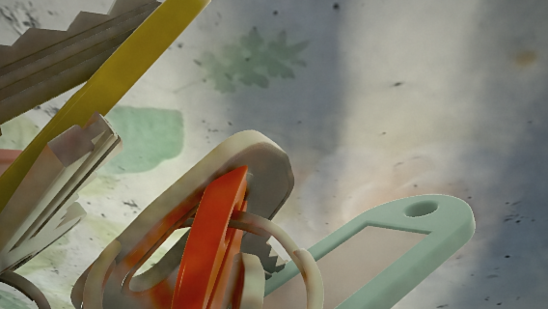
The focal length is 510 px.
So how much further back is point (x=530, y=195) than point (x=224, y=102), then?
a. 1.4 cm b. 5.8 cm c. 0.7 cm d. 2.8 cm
d.
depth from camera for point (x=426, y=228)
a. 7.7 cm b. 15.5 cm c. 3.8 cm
a.
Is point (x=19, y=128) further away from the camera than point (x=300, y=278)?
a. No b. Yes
b.
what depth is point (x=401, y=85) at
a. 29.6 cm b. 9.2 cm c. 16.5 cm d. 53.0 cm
c.
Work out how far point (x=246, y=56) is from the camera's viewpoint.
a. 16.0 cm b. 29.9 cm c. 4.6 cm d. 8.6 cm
a.
